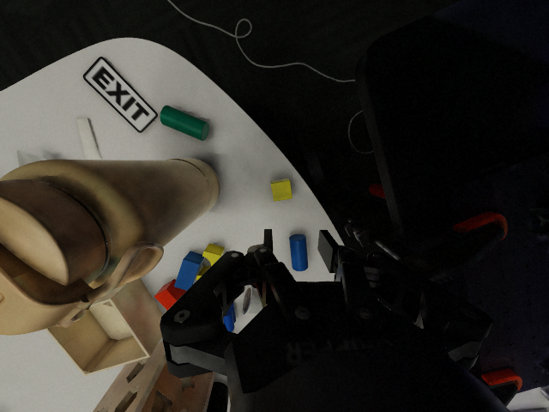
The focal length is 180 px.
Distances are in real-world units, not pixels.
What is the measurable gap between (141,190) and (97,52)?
286 mm

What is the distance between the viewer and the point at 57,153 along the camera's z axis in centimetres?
28.5

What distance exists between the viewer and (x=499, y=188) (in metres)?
0.17

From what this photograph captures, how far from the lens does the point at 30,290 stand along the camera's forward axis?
76 mm

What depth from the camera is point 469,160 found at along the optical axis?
0.17 m

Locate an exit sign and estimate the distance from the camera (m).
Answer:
(117, 85), 0.261 m

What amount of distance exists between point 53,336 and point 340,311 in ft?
1.60

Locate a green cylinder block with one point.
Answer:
(195, 124)

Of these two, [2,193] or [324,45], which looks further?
[324,45]

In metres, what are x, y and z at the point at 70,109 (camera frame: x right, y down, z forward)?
(-0.308, -0.146, 0.270)

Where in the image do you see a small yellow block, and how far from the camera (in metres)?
(278, 192), 0.283 metres

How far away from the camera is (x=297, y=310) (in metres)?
0.07

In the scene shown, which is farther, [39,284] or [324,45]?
[324,45]

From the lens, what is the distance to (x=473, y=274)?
0.19 meters

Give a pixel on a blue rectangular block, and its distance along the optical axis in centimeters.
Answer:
(190,263), 30.9 centimeters

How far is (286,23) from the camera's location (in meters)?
0.82

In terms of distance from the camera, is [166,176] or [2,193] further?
[166,176]

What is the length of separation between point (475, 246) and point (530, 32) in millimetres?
182

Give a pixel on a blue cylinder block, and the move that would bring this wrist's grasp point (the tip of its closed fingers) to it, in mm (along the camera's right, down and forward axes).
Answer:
(300, 243), offset (25, 33, 134)

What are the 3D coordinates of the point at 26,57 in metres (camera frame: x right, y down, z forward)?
(-1.137, -0.681, 0.819)

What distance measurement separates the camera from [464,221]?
0.17 m

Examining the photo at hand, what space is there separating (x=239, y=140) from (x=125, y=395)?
473mm
